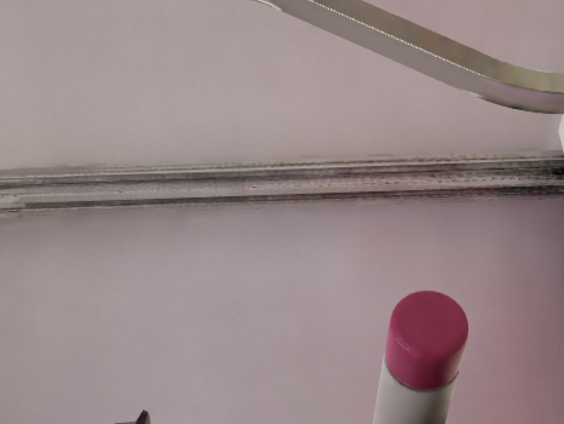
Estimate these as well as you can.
| lens-to-surface at (68, 184) distance | 901 mm |
| lens-to-surface at (501, 62) distance | 421 mm |
| lens-to-surface at (524, 75) distance | 419 mm |
| lens-to-surface at (381, 179) distance | 896 mm |
| lens-to-surface at (424, 343) distance | 124 mm |
| lens-to-surface at (380, 19) distance | 426 mm |
| the surface at (535, 189) z-depth | 914 mm |
